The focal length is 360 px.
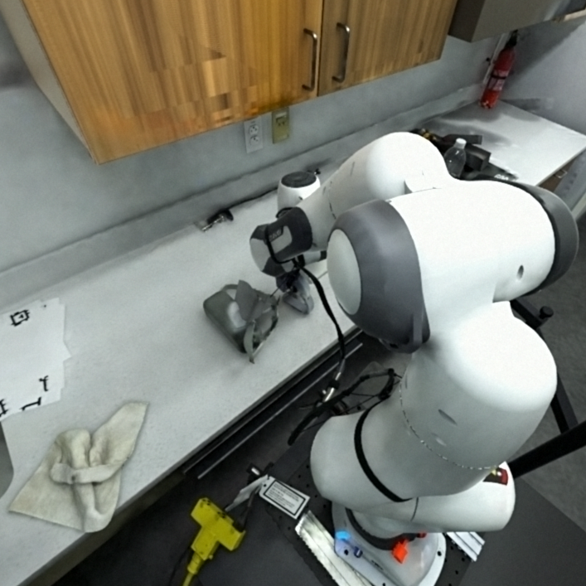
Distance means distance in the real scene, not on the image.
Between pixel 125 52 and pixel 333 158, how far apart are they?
3.474 ft

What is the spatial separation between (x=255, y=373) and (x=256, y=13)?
74.0 cm

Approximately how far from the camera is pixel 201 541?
73.7 centimetres

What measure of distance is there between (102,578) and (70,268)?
3.593 feet

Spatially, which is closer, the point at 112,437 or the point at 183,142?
the point at 112,437

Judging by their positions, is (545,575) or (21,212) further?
(21,212)

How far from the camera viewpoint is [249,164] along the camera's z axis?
1.196m

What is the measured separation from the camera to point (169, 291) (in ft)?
3.420

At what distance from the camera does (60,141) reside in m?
0.819

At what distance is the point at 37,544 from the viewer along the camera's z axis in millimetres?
716

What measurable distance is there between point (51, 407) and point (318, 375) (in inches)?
25.33

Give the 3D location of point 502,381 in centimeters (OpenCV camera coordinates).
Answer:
(14.6, 6.0, 24.5)

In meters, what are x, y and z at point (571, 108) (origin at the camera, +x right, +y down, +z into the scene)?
(1.434, -0.948, 1.624)

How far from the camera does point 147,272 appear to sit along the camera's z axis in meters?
1.083

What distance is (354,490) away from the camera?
437 mm

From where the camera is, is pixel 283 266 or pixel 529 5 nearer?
pixel 283 266

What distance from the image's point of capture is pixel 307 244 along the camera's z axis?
18.49 inches
